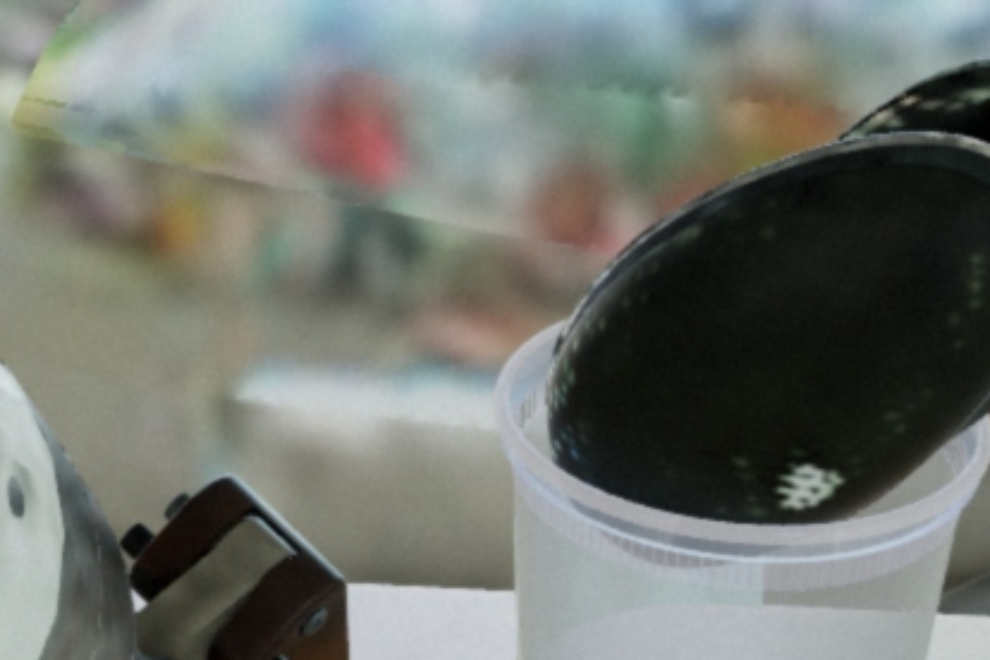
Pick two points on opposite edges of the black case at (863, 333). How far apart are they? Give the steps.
Physical size ≈ 7.5 cm
Opposite edges: (770, 162), (930, 456)
Apparent size = sqrt((930 - 770)^2 + (456 - 162)^2) = 335 px
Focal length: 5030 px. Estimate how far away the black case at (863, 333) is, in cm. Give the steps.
Distance from the camera = focal length * physical size / apparent size = 5030 * 7.5 / 335 = 112.6 cm
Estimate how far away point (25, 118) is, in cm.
242.1
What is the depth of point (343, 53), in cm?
237.0
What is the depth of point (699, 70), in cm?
231.5
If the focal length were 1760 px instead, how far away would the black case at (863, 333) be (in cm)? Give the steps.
Distance from the camera = focal length * physical size / apparent size = 1760 * 7.5 / 335 = 39.4 cm
